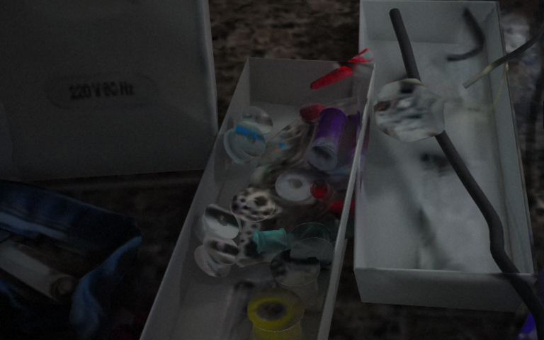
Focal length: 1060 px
Q: How wide is the purple thread spool at (336, 122), for grasping purposes?
A: 1.3 cm
